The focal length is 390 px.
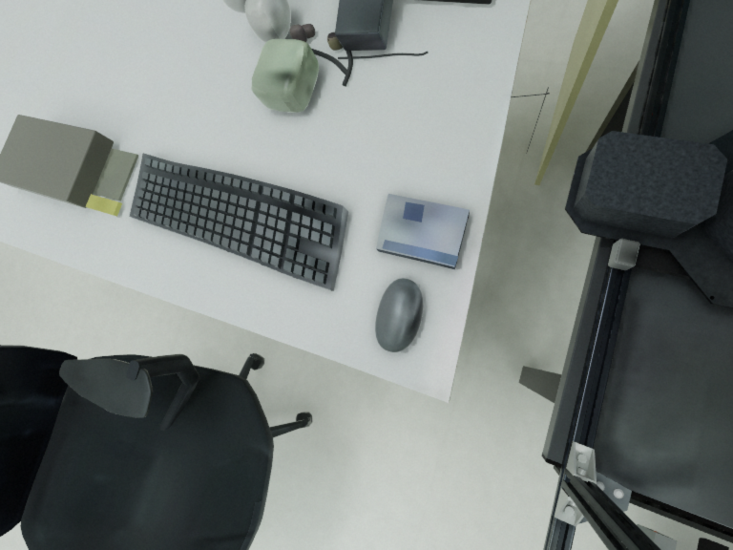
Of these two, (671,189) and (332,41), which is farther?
(332,41)

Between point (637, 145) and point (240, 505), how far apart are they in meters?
0.855

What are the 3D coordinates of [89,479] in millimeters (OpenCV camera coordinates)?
(-601, 443, 848)

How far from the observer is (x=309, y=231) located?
549 mm

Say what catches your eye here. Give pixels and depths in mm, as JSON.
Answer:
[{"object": "pale green block", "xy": [288, 92], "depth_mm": 569}, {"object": "flat rectangular box", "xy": [408, 222], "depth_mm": 523}, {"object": "keyboard", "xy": [296, 226], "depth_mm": 553}, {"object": "mouse", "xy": [397, 335], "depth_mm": 484}]

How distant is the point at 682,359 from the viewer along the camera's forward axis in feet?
1.374

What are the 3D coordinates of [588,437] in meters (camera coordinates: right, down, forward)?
(0.230, 0.169, 0.407)

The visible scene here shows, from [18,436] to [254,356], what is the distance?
0.572 metres

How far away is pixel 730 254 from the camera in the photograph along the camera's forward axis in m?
0.395

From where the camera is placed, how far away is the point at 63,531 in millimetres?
837

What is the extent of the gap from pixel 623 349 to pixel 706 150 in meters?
0.216

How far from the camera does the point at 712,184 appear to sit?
1.233 feet

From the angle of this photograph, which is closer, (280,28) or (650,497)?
(650,497)

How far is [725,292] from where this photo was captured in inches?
15.57

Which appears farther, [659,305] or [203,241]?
[203,241]

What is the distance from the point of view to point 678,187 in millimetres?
383

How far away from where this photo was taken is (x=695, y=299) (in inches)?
16.78

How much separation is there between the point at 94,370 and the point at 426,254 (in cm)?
58.9
